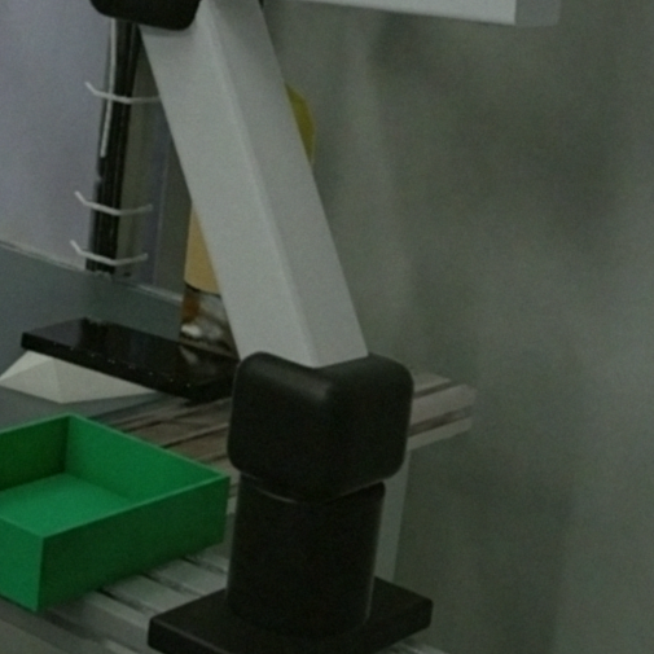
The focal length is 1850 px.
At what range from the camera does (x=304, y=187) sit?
2.603 ft

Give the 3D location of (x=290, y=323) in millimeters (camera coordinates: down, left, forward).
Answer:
(-2, 15, 771)

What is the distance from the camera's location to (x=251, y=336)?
786 mm

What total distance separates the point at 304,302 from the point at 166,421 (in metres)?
0.344

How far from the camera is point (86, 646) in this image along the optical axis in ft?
2.746

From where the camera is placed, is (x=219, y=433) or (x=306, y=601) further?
(x=219, y=433)

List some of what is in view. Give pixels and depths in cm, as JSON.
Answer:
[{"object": "green bin", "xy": [43, 479], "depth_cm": 95.8}, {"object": "white faceted block", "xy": [65, 385], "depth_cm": 108.0}]

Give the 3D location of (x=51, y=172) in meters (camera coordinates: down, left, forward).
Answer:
(-0.122, 0.218, 1.449)

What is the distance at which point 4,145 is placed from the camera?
147.5 centimetres

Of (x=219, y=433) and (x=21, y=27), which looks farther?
(x=21, y=27)

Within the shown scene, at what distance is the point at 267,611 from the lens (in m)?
0.787

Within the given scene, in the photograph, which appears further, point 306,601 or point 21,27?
point 21,27

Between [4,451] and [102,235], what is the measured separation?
0.460 metres

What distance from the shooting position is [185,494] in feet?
2.889

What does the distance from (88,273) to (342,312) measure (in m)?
0.623

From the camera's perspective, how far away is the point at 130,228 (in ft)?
4.471

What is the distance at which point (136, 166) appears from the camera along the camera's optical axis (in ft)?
4.428

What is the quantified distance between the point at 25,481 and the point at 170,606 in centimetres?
14.7
